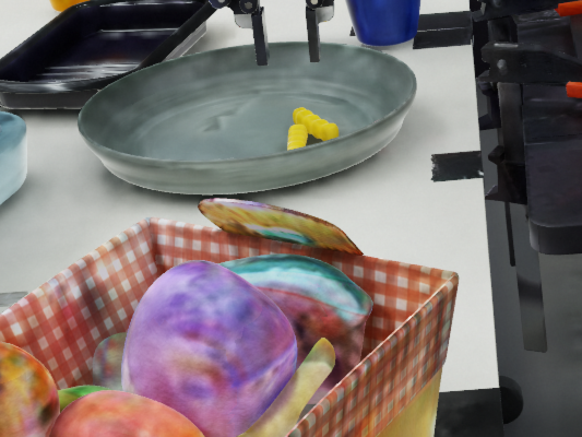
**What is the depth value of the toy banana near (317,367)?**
0.65 m.

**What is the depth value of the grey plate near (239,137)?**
1.13 m.

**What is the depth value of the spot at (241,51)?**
1.23 m.

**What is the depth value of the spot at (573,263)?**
2.53 m.

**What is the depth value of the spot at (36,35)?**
1.35 m.

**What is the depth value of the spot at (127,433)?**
0.60 m.

